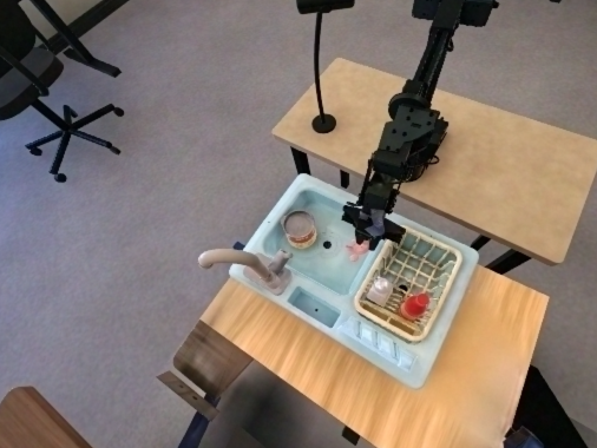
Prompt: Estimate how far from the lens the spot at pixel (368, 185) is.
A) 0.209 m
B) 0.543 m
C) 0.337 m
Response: C

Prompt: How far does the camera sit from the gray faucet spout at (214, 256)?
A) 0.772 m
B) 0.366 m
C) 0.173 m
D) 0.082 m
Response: B

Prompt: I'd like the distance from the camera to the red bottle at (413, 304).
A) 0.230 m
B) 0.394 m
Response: B

